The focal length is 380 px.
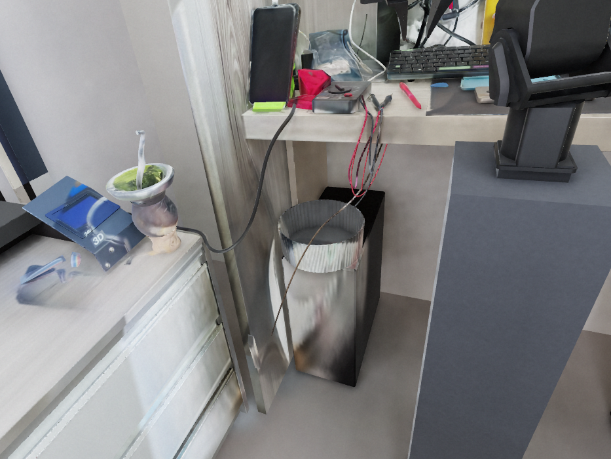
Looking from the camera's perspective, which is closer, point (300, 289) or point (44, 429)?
point (44, 429)

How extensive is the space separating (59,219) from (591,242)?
2.295ft

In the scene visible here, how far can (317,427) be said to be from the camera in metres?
0.968

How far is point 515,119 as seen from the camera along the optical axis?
0.384 meters

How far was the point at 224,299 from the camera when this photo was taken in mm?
1374

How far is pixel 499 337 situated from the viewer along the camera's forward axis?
0.462m

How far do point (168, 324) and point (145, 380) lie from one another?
9.4cm

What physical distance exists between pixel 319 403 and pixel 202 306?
0.492 meters

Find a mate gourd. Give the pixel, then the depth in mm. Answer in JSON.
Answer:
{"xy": [156, 218], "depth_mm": 596}

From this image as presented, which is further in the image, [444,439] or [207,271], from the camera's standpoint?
[207,271]

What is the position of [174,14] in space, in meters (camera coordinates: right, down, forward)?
(-0.180, -0.295, 0.500)

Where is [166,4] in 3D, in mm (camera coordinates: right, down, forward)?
(-402, -645, 1046)

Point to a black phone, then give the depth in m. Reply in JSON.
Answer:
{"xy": [271, 49], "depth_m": 0.658}

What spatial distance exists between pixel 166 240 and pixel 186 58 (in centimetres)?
29.6

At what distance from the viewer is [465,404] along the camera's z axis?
54.2 centimetres

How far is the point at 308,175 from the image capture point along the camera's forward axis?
3.302 ft

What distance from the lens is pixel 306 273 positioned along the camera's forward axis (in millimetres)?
882

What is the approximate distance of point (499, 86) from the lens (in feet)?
1.204

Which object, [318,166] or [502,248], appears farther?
[318,166]

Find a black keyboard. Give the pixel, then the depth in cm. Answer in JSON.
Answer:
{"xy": [477, 62], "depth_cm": 72.3}
